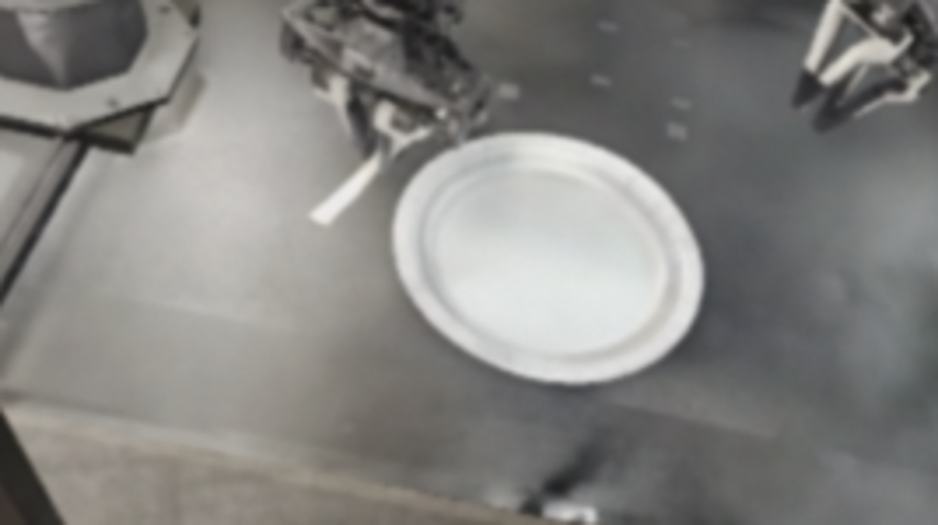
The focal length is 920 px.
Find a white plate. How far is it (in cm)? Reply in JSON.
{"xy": [516, 250], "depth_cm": 78.5}
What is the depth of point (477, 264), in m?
0.77
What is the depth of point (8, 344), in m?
0.66
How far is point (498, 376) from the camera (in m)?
0.71
